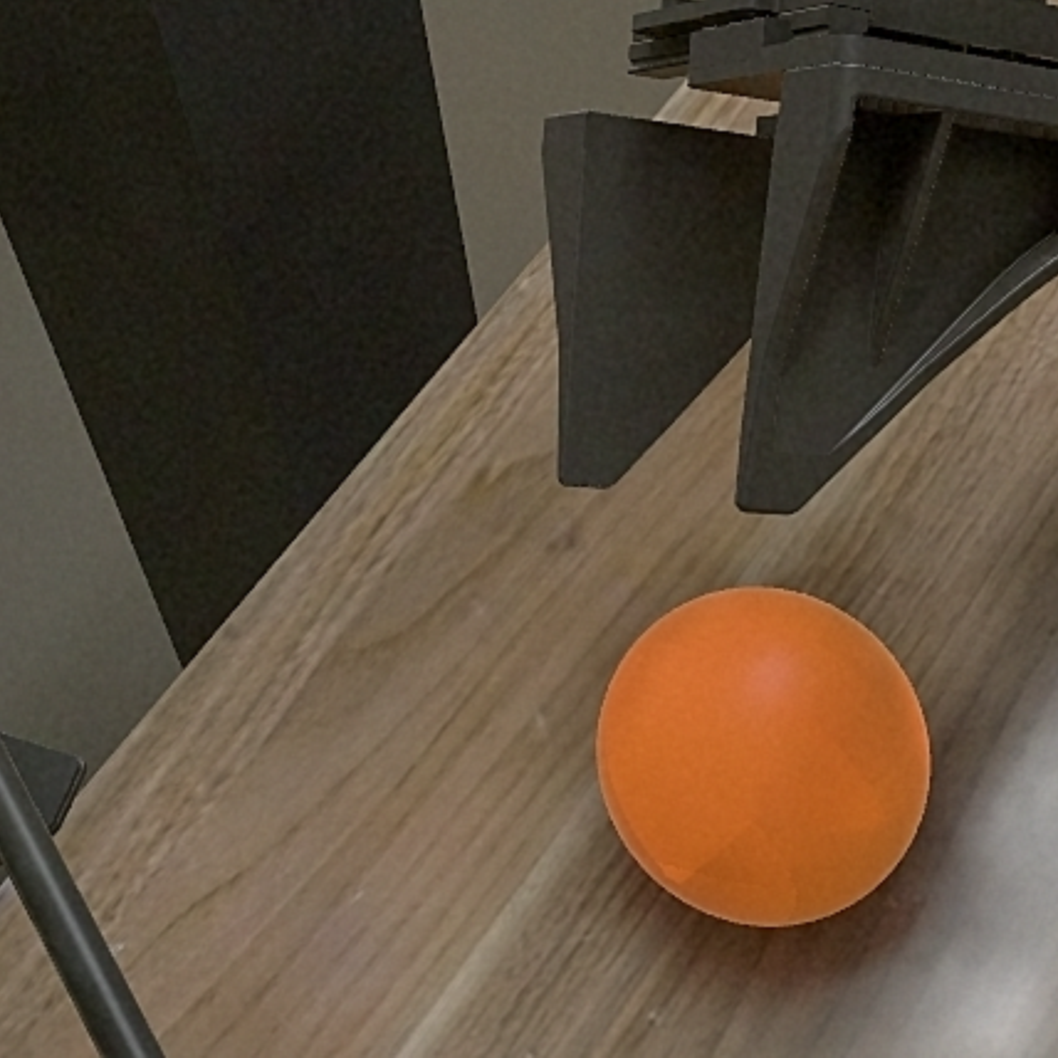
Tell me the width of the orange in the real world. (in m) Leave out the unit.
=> 0.07
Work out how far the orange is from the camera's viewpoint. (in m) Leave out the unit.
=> 0.55
